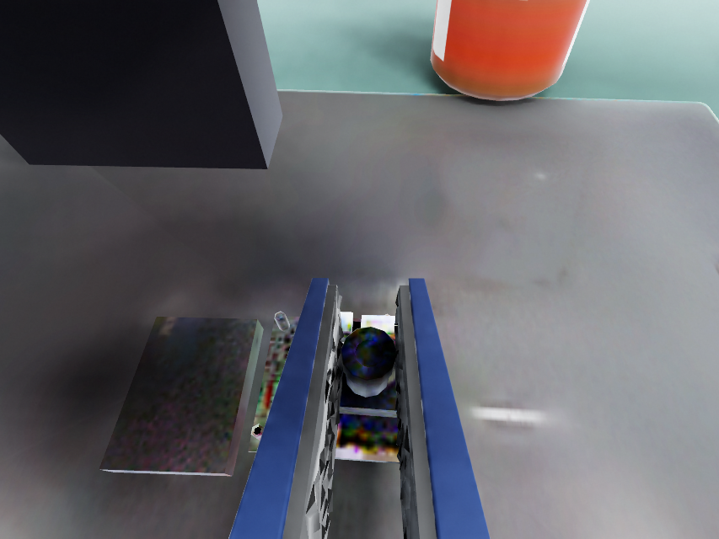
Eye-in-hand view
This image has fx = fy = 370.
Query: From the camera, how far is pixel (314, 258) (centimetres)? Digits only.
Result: 14.4
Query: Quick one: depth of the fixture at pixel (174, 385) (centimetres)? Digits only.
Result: 11.1
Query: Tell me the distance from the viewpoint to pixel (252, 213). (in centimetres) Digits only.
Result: 15.8
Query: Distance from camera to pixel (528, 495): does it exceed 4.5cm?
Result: yes
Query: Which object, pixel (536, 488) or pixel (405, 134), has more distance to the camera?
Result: pixel (405, 134)
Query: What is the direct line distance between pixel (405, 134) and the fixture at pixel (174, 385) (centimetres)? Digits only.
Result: 14.5
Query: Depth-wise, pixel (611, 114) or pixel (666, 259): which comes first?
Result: pixel (666, 259)
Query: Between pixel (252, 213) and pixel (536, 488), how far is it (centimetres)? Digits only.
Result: 13.6
